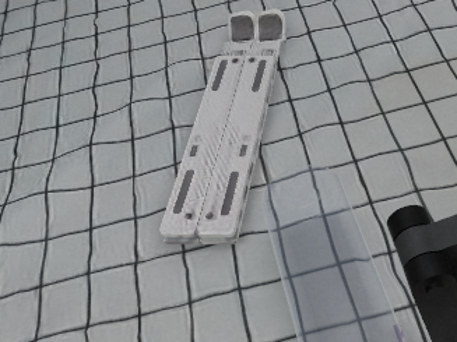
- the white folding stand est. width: 64 millimeters
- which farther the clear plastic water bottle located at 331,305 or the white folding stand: The white folding stand
